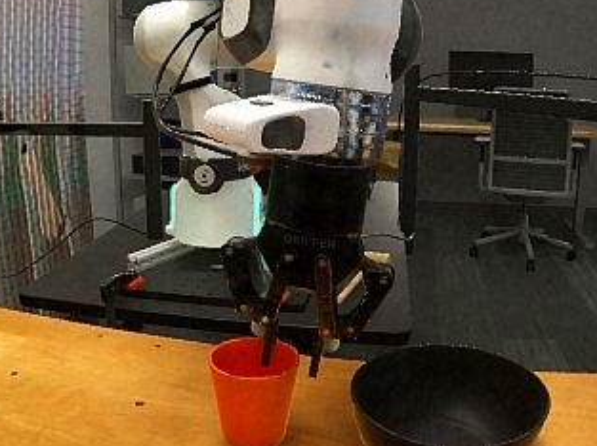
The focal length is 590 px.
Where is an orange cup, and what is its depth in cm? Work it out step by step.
Location: (258, 393)
Edge pixels: (215, 394), (293, 394)
Apparent size = 293 - 215 = 78 px
True size ≈ 6.5 cm
Distance from the camera = focal length * true size / apparent size = 590 * 6.5 / 78 = 49.2 cm
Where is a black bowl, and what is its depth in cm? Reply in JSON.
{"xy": [420, 439], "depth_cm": 47.2}
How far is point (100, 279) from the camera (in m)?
0.958
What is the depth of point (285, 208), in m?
0.416
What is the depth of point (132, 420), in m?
0.531
